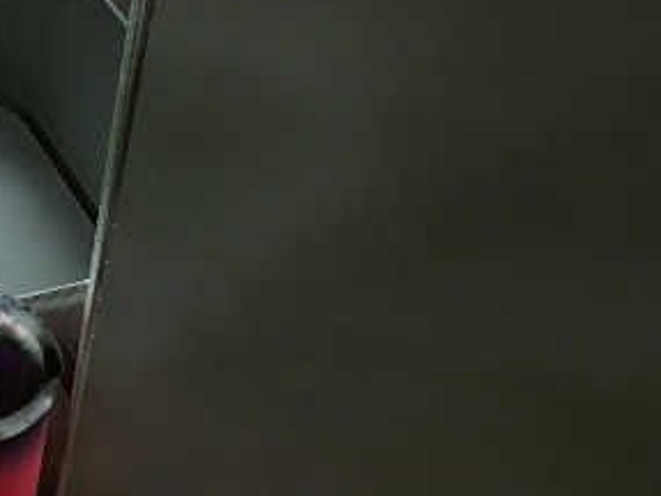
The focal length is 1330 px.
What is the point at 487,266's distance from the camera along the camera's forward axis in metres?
0.51

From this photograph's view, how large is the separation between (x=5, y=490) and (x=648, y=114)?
285mm

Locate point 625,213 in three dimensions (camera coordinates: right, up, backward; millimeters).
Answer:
(102, 12, -491)

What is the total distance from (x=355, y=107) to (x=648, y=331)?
0.15 metres

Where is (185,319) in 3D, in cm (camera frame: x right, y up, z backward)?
(-5.7, -2.8, -52.0)

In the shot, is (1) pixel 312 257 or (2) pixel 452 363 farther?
(2) pixel 452 363

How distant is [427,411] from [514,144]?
0.14 m

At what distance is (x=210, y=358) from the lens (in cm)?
53.5

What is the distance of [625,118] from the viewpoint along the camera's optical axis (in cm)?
46.4

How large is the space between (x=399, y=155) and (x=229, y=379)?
12.9cm

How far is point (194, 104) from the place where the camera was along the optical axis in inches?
17.84

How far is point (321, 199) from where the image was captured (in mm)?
482

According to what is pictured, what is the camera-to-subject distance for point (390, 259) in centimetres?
50.2

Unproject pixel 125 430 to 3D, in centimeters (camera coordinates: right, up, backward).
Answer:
(-8.7, -7.8, -56.3)

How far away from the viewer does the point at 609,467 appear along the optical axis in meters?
0.58

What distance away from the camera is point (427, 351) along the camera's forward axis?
21.08 inches

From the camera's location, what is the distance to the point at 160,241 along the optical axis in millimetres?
493

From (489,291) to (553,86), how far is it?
9.3 cm

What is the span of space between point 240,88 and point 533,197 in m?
0.11
